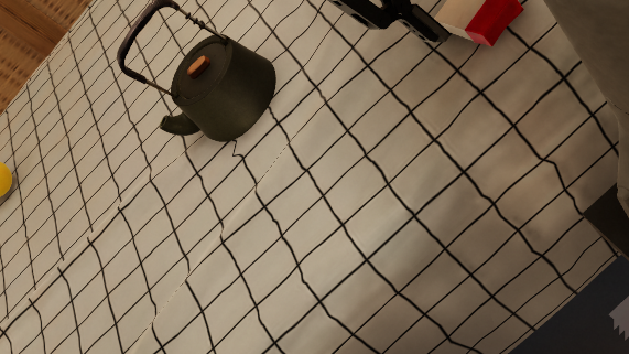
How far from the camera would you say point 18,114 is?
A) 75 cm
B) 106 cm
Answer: B
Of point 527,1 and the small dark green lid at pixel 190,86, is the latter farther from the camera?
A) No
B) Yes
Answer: B
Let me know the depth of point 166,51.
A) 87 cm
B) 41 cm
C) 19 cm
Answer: A
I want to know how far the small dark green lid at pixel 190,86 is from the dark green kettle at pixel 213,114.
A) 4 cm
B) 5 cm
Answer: A
